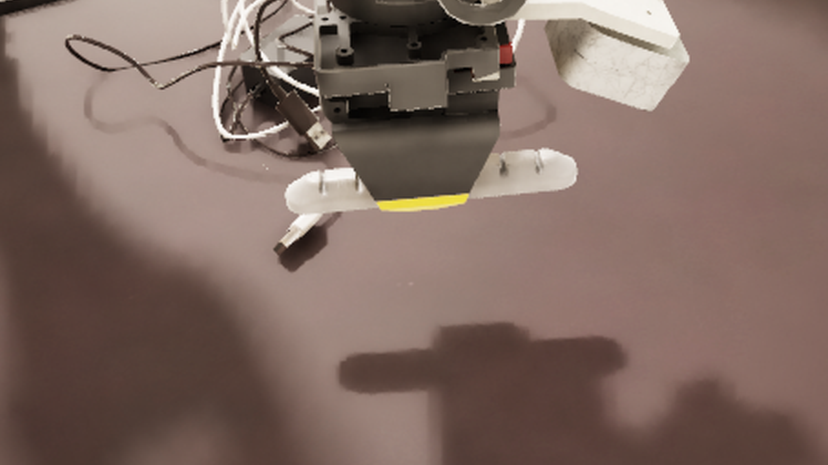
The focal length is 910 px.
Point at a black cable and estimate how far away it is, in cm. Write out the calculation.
Pixel: (307, 119)
Endpoints: (260, 72), (324, 144)
Size in pixels = sqrt((324 - 260)^2 + (144 - 72)^2) = 96 px
Physical size: about 5.3 cm
Depth = focal length * physical size / size in pixels = 910 * 5.3 / 96 = 50.2 cm
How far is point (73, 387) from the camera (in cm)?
41.2
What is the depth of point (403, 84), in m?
0.293
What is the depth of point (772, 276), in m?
0.439
